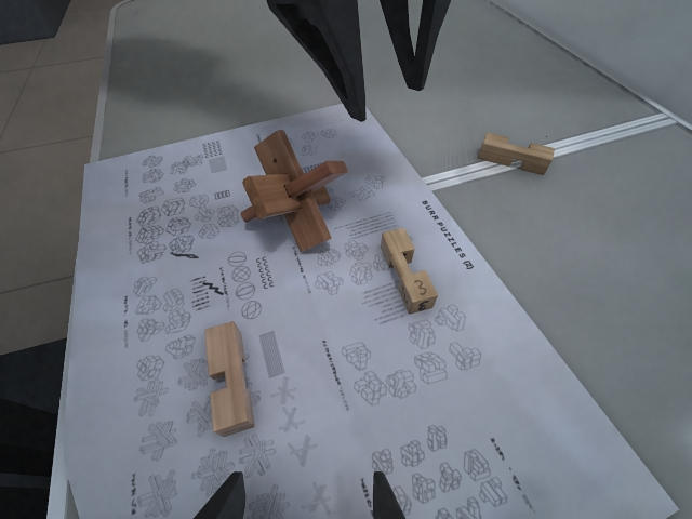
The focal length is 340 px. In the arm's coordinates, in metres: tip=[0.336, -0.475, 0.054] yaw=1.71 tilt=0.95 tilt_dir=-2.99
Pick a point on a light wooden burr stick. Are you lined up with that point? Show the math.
Light wooden burr stick: pixel (228, 356)
Where the gripper would land if lowered vertically: (325, 491)
Offset right in the picture ≈ -0.058 m
Offset up in the picture ≈ 0.067 m
Picture right, in the arm's axes = (cos(yaw), sin(yaw)) = (cos(1.71), sin(1.71)) = (-0.139, 0.990)
Picture up, in the arm's axes = (-sin(yaw), cos(yaw)) = (-0.990, -0.139)
Move = offset right · picture right + offset up · picture up = -0.058 · (-0.139, 0.990) + 0.067 · (-0.990, -0.139) = (-0.058, -0.067) m
Goal = tip + move = (0.336, -0.475) + (-0.058, -0.067) = (0.278, -0.542) m
Length of the move = √((-0.058)² + (-0.067)²) = 0.089 m
Lined up (within 0.02 m)? 0.089 ≥ 0.02, so no
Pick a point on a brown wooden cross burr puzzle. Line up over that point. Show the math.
Brown wooden cross burr puzzle: pixel (303, 182)
Where the gripper would land if lowered vertically: (325, 491)
Offset right in the picture ≈ -0.018 m
Offset up in the picture ≈ 0.178 m
Picture right, in the arm's axes = (cos(yaw), sin(yaw)) = (cos(1.71), sin(1.71)) = (-0.139, 0.990)
Picture up, in the arm's axes = (-sin(yaw), cos(yaw)) = (-0.990, -0.139)
Move = offset right · picture right + offset up · picture up = -0.018 · (-0.139, 0.990) + 0.178 · (-0.990, -0.139) = (-0.174, -0.043) m
Goal = tip + move = (0.336, -0.475) + (-0.174, -0.043) = (0.162, -0.518) m
Length of the move = √((-0.174)² + (-0.043)²) = 0.179 m
Lined up to begin with (within 0.02 m)? 0.179 ≥ 0.02, so no
